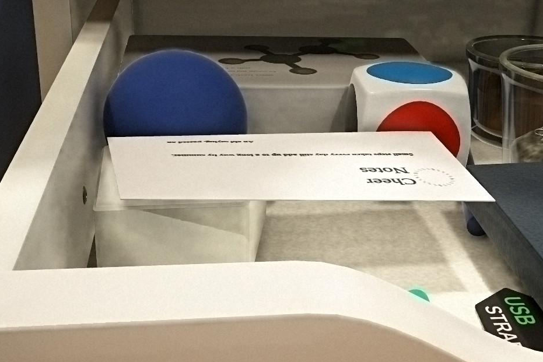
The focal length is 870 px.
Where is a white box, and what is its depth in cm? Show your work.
Position in the image: (177, 211)
Endpoints: (93, 202), (484, 188)
Span in pixels = √((484 − 93)² + (202 − 188)²) = 391 px
Real span ≈ 13.8 cm
Depth = focal length × real span ÷ span in pixels = 870 × 13.8 ÷ 391 = 30.7 cm
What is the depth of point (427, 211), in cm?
39.0
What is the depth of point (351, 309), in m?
0.123
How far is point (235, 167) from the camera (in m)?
0.323
